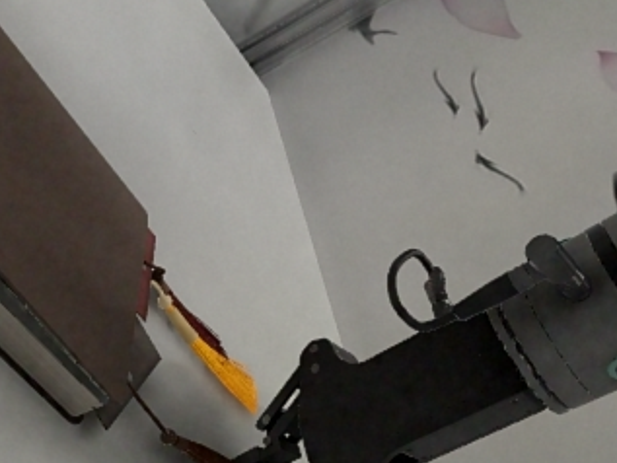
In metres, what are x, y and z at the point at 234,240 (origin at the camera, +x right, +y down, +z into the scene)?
(-0.053, 0.006, 0.529)

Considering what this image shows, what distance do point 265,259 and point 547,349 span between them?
328 millimetres

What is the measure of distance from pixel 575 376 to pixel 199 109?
401 millimetres

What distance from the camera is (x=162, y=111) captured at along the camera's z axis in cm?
51.2

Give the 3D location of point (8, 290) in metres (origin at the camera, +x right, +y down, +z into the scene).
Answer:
(-0.094, 0.019, 0.224)

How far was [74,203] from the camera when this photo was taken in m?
0.29

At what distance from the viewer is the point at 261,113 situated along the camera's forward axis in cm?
82.7

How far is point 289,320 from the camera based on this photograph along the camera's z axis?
564 millimetres

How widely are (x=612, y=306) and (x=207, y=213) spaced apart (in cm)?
29.2

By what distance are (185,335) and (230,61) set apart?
0.49m

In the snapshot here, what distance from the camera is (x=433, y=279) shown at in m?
0.33

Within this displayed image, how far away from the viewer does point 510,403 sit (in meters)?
0.29

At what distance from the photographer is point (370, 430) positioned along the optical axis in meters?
0.31

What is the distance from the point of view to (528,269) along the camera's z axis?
0.844 feet

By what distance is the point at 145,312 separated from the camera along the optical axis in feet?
1.05

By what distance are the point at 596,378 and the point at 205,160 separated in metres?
0.34

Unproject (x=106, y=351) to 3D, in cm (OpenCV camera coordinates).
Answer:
(-7.2, 4.3, 25.8)
